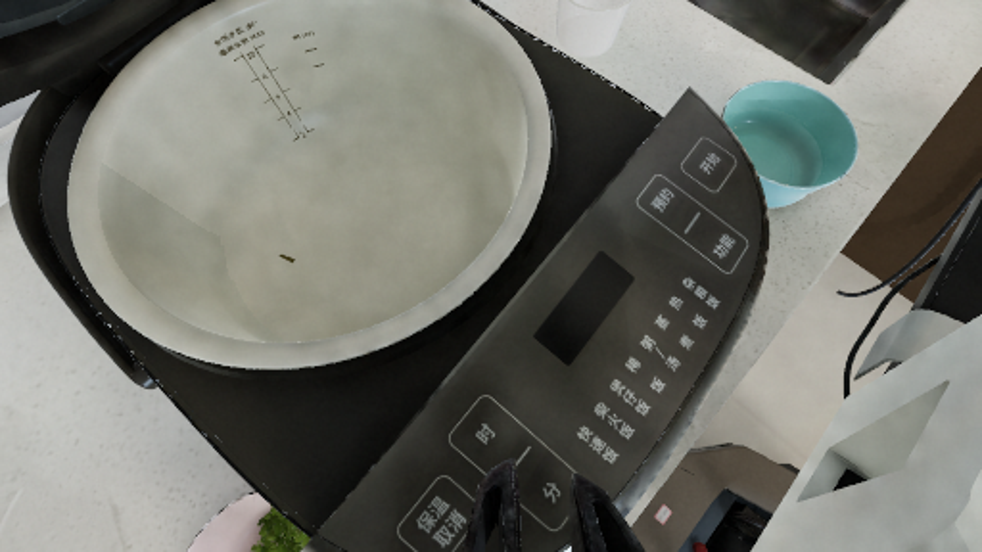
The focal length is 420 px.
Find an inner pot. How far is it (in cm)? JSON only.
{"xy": [250, 198], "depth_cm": 30.9}
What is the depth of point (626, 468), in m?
0.137
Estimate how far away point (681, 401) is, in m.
0.144
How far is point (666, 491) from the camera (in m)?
0.831
